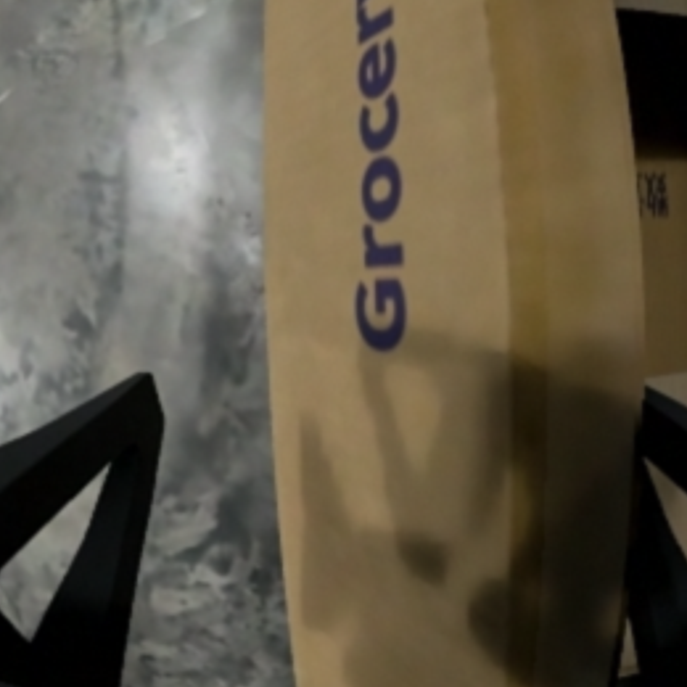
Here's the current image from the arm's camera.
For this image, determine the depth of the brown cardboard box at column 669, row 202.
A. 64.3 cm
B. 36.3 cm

B. 36.3 cm

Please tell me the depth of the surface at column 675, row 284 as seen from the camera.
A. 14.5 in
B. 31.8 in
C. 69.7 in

A. 14.5 in

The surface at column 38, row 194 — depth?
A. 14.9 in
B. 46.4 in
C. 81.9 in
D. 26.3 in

A. 14.9 in

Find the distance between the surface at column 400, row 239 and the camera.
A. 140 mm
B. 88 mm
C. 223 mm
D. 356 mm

A. 140 mm

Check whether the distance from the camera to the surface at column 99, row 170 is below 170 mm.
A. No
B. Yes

A. No

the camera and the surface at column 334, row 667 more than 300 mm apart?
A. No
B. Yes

A. No

